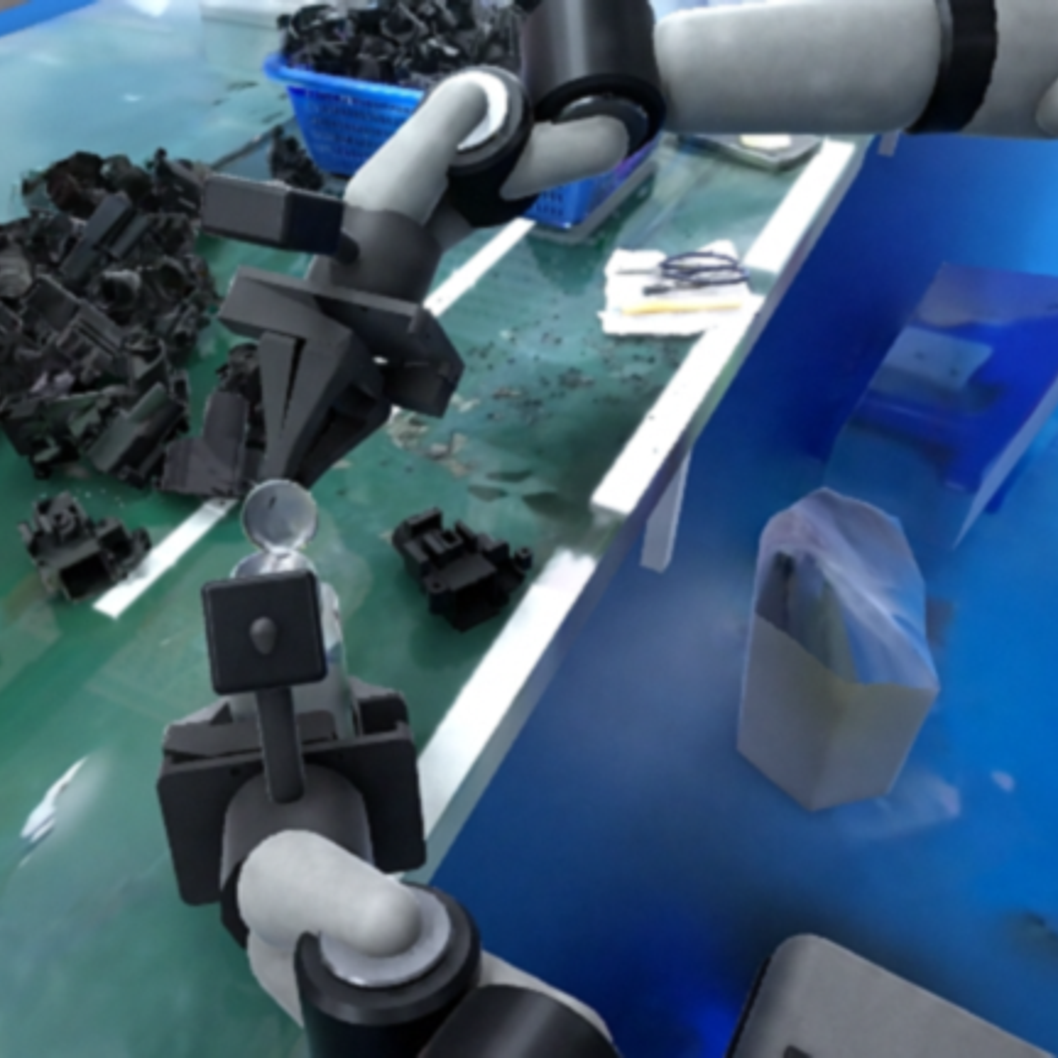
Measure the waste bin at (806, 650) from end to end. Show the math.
Physical size ~ 40.8 cm
Endpoints: (825, 808), (863, 502)
Size in the image = sqrt((863 - 825)**2 + (808 - 502)**2) = 308 px
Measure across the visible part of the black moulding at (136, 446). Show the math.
Physical size ~ 7.0 cm
Endpoints: (112, 476), (177, 396)
Size in the image = sqrt((177 - 112)**2 + (476 - 396)**2) = 103 px
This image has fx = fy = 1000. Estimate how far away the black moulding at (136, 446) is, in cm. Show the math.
Depth = focal length * physical size / size in the image = 1000 * 7.0 / 103 = 68.0 cm
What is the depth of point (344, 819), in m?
0.373
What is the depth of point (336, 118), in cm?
101.5
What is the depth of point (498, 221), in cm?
48.9
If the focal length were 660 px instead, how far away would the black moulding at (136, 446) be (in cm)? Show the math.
Depth = focal length * physical size / size in the image = 660 * 7.0 / 103 = 44.9 cm
